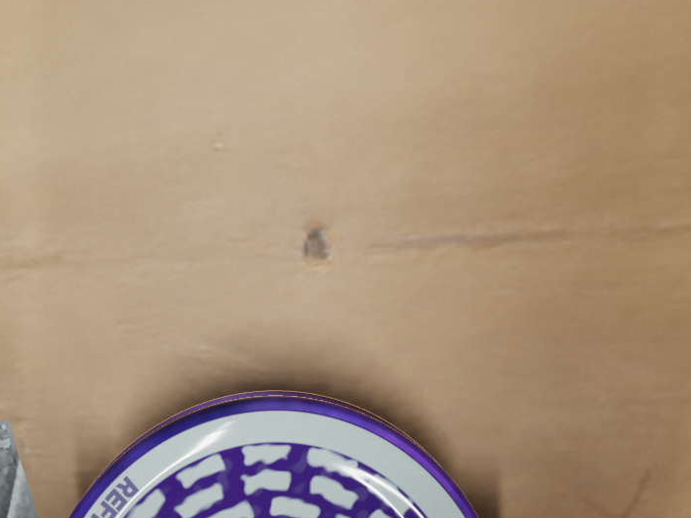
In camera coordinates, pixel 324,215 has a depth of thirteen centimetres.
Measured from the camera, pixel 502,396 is thirteen centimetres away.
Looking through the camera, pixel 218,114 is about twelve centimetres away.
